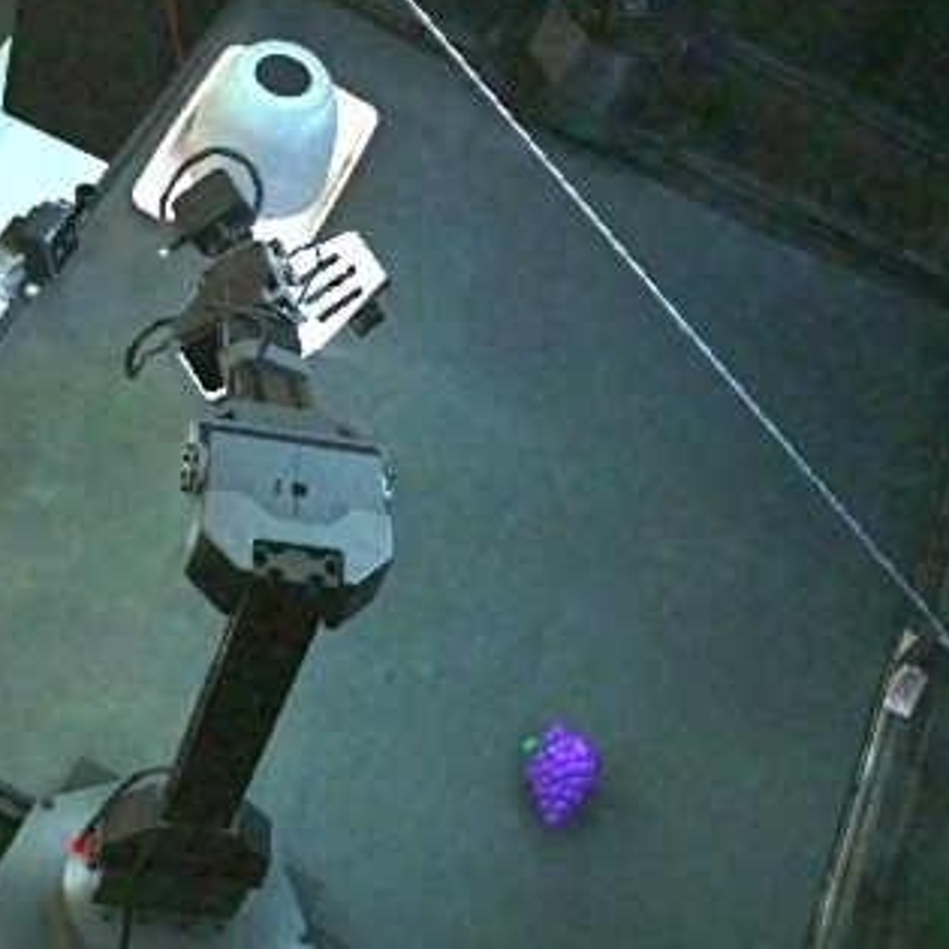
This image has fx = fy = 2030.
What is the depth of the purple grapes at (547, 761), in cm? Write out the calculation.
Actual span ≈ 5.2 cm
Opposite edges: (527, 741), (581, 794)
Apparent span = √((581 - 527)² + (794 - 741)²) = 76 px
Depth = focal length · actual span / apparent span = 2030 · 5.2 / 76 = 138.9 cm
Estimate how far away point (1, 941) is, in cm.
127.3
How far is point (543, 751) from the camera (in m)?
1.43
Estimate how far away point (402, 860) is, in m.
1.40
